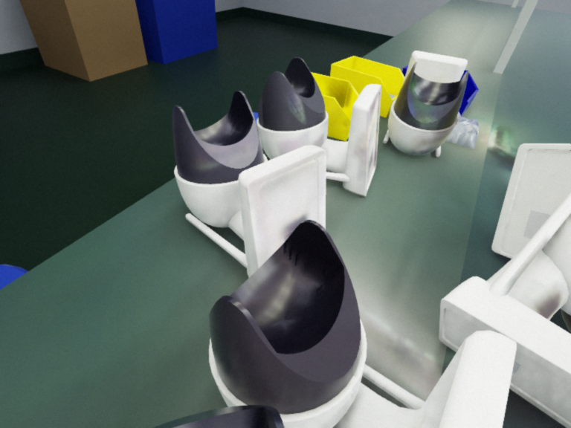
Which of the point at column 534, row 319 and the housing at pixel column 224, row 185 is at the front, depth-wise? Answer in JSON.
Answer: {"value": "point at column 534, row 319"}
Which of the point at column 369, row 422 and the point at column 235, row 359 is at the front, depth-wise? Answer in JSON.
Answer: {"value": "point at column 235, row 359"}
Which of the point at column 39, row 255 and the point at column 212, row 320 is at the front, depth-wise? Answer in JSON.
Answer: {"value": "point at column 212, row 320"}
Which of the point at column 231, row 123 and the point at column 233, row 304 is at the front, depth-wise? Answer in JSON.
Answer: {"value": "point at column 233, row 304"}
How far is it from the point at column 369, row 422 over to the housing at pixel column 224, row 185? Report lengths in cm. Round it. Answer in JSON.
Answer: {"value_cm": 26}
